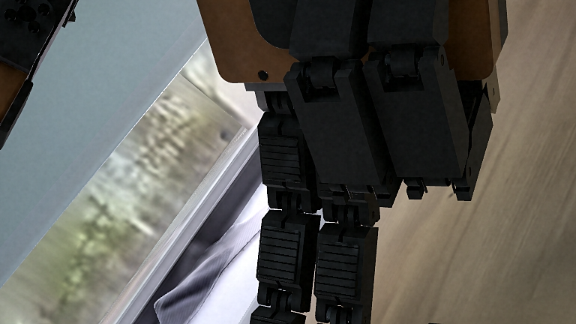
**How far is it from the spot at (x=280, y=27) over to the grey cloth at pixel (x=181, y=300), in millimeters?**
785

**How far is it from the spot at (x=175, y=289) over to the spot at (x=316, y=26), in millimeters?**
849

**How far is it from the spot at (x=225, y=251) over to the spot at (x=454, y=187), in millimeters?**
818

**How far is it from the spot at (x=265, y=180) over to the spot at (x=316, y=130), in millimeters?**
104

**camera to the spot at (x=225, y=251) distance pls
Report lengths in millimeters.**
1059

